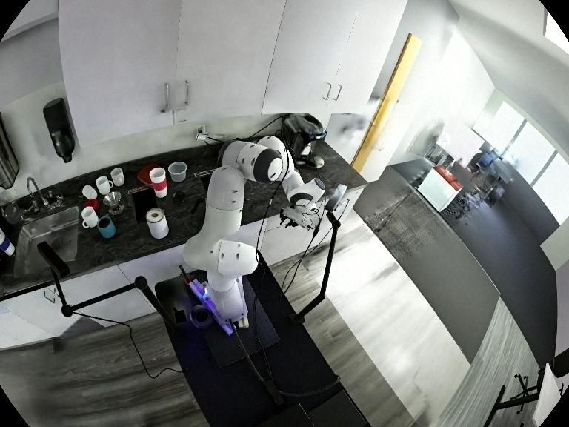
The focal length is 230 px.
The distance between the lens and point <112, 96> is 24.4 inches.
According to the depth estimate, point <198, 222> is 44.4 inches from the camera.
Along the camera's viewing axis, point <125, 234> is 38.0 inches out.
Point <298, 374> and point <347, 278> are 54.4 inches apart.
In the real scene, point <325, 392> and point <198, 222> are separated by 40.8 inches, point to point.
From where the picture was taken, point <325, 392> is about 31.3 inches away.
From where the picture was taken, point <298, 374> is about 33.1 inches away.
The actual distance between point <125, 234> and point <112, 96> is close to 26.5 inches.
